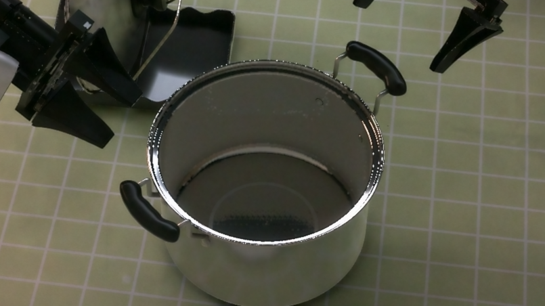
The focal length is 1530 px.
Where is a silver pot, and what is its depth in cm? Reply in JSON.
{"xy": [256, 155], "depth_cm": 160.5}
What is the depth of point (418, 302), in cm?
148.2
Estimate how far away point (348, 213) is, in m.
1.407
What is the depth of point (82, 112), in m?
1.442
